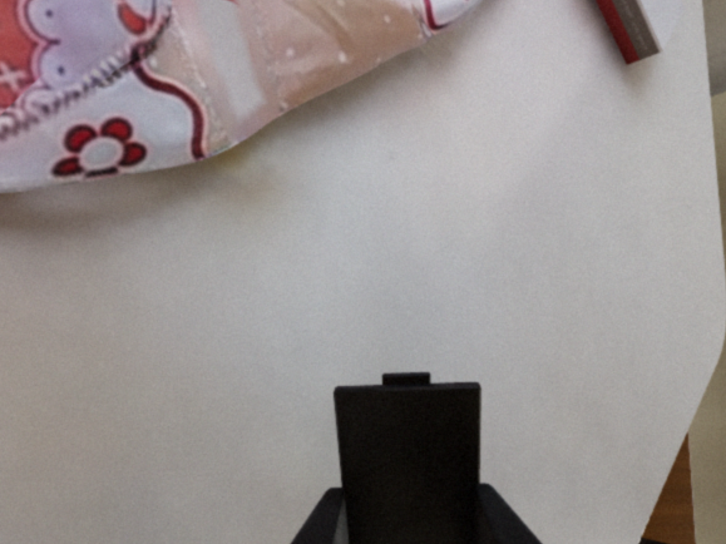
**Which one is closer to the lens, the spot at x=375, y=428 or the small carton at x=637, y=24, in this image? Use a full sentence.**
Of the spot at x=375, y=428 and the small carton at x=637, y=24, the one in front from the camera's view is the spot at x=375, y=428.

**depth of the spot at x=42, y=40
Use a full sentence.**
In camera coordinates, the spot at x=42, y=40 has a depth of 6.1 inches.

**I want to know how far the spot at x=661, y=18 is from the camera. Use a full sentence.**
The distance between the lens and the spot at x=661, y=18 is 13.4 inches.

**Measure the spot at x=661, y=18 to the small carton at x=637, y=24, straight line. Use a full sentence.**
Taking depth into account, the spot at x=661, y=18 and the small carton at x=637, y=24 are 0.8 inches apart.

